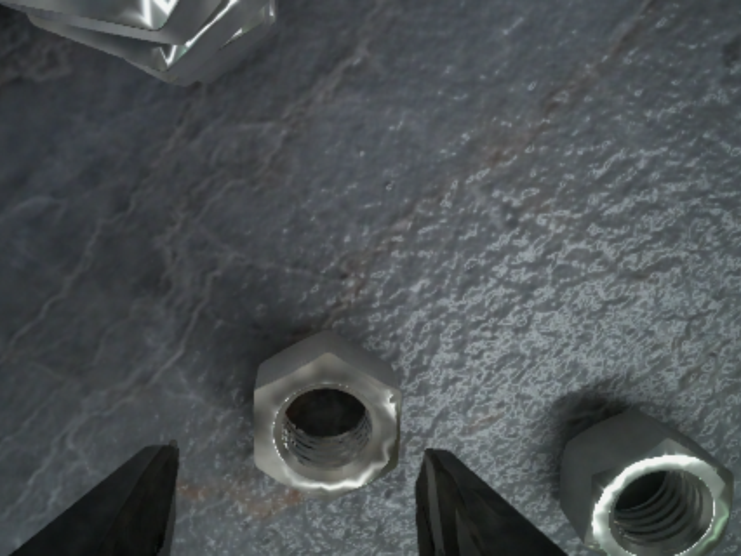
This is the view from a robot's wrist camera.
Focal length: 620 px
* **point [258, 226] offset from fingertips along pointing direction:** 2.5 cm
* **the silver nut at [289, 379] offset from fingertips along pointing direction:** 0.9 cm
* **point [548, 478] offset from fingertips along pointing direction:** 1.8 cm
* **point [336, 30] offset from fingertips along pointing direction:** 2.9 cm
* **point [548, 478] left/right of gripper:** right
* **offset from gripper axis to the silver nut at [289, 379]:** left by 0.2 cm, up by 1.4 cm
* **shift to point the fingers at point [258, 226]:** left by 0.7 cm, up by 3.4 cm
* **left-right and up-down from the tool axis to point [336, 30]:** right by 0.5 cm, up by 6.4 cm
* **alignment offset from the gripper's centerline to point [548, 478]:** right by 4.6 cm, down by 1.4 cm
